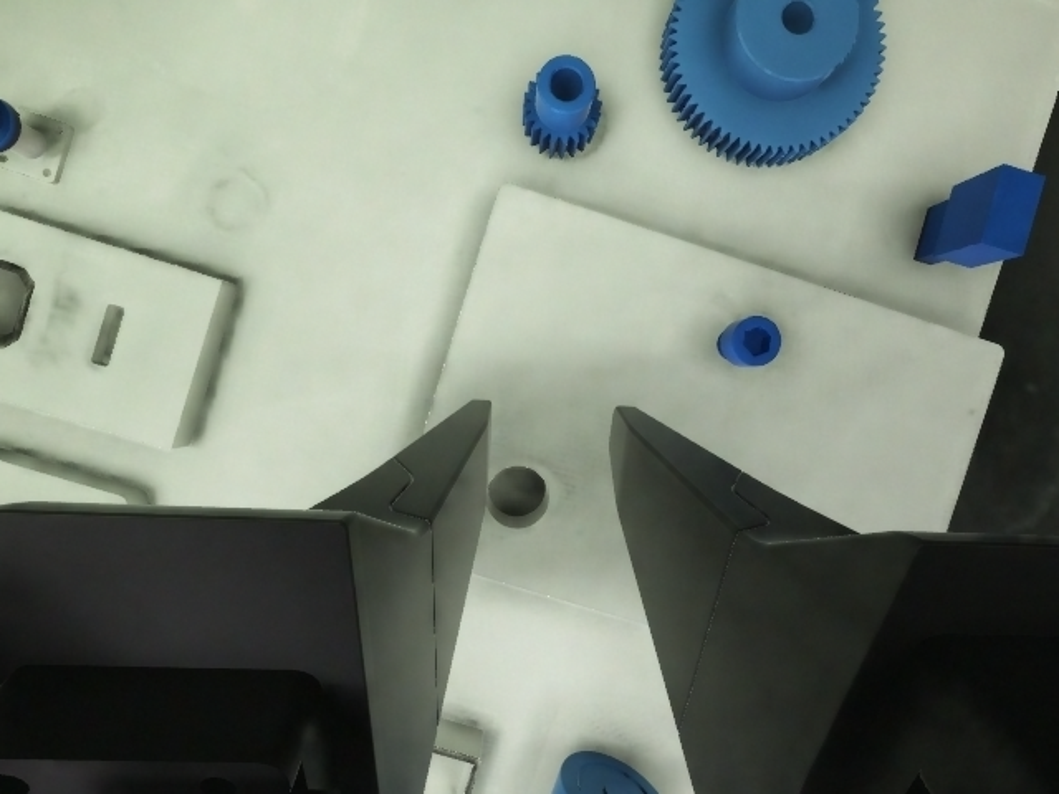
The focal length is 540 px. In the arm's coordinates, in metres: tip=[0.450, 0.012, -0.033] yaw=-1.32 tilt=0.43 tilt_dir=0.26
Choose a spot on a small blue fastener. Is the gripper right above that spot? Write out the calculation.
Small blue fastener: at (757, 341)
Going straight down, the gripper lands at: (540, 416)
Gap right in the picture ≈ 0.054 m
Gap up in the picture ≈ 0.023 m
Picture right, in the arm's axes = (cos(yaw), sin(yaw)) = (cos(-1.32), sin(-1.32)) = (0.248, -0.969)
Picture up, in the arm's axes = (-sin(yaw), cos(yaw)) = (0.969, 0.248)
Move = gap right × picture right + gap up × picture up = 0.054 × (0.248, -0.969) + 0.023 × (0.969, 0.248) = (0.036, -0.047) m
New position = tip + move = (0.450, 0.012) + (0.036, -0.047) = (0.486, -0.035) m
Length of the move = √(0.036² + (-0.047)²) = 0.059 m
Lined up (within 0.02 m)? 0.059 ≥ 0.02, so no
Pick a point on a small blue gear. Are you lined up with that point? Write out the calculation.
Small blue gear: at (548, 111)
Going straight down, the gripper lands at: (540, 416)
Gap right in the picture ≈ -0.002 m
Gap up in the picture ≈ 0.081 m
Picture right, in the arm's axes = (cos(yaw), sin(yaw)) = (cos(-1.32), sin(-1.32)) = (0.248, -0.969)
Picture up, in the arm's axes = (-sin(yaw), cos(yaw)) = (0.969, 0.248)
Move = gap right × picture right + gap up × picture up = -0.002 × (0.248, -0.969) + 0.081 × (0.969, 0.248) = (0.078, 0.022) m
New position = tip + move = (0.450, 0.012) + (0.078, 0.022) = (0.528, 0.034) m
Length of the move = √(0.078² + 0.022²) = 0.081 m
Lined up (within 0.02 m)? 0.081 ≥ 0.02, so no
